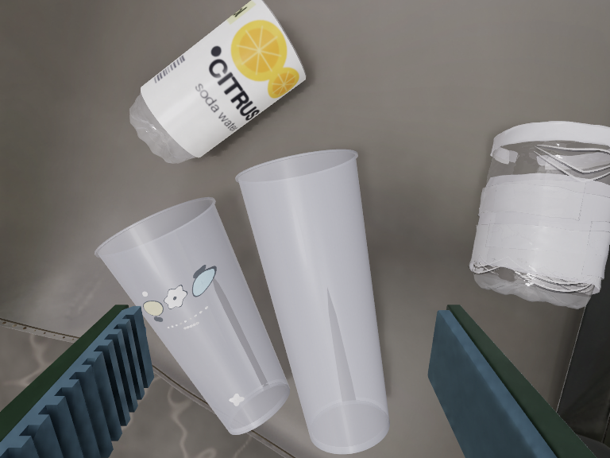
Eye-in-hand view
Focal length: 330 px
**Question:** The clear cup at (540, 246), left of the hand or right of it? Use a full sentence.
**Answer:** To center on the clear cup at (540, 246), the arm must translate right.

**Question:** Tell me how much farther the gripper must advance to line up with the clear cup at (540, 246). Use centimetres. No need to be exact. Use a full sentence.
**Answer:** Along where the gripper points, the separation between its tips and the clear cup at (540, 246) is 9 centimetres.

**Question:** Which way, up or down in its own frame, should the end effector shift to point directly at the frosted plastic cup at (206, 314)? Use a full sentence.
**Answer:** In the end effector's frame, the vertical direction toward the frosted plastic cup at (206, 314) is down.

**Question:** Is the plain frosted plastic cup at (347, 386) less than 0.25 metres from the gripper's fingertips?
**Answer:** yes

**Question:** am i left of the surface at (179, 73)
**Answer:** no

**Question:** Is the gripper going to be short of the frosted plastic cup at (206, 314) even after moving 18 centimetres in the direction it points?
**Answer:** no

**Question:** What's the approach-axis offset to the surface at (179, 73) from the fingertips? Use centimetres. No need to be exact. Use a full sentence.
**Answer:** In the gripper's forward direction, the gap from the tips to the surface at (179, 73) measures 16 centimetres.

